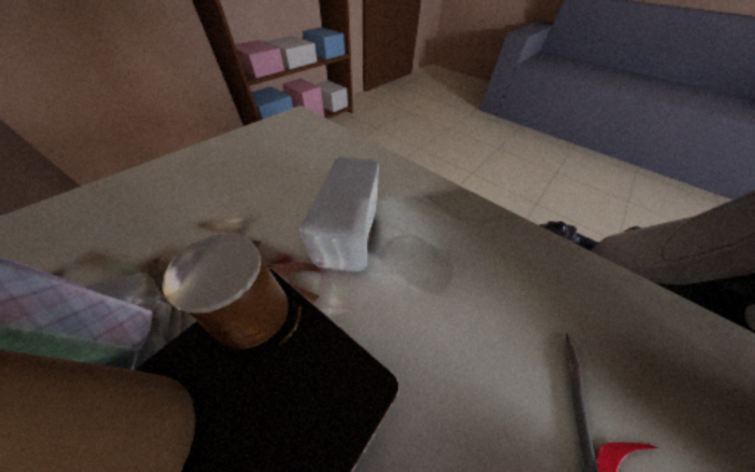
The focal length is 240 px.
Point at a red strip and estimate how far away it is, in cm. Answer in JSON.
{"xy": [614, 455], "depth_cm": 17.9}
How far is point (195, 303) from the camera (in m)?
0.10
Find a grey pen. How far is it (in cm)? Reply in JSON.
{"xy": [578, 409], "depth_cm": 19.3}
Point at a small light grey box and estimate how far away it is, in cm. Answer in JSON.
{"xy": [328, 230], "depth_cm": 22.5}
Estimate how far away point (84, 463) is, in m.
0.07
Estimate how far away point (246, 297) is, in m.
0.12
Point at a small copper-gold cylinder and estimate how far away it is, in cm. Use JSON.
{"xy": [218, 291], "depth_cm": 10.9}
